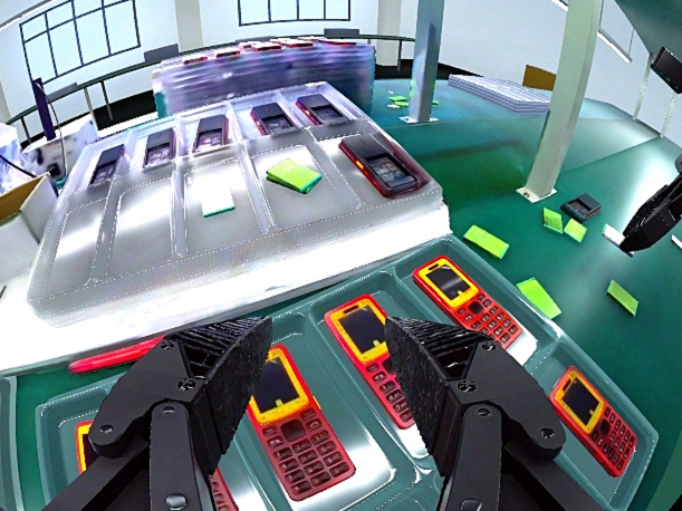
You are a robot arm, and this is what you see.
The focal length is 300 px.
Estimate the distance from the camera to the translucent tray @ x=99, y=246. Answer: About 0.235 m
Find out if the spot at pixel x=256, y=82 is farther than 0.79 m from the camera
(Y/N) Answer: N
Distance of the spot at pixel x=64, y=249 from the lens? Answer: About 0.243 m
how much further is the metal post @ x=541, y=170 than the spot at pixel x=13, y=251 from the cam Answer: About 0.181 m
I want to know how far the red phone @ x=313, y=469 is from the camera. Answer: About 0.163 m
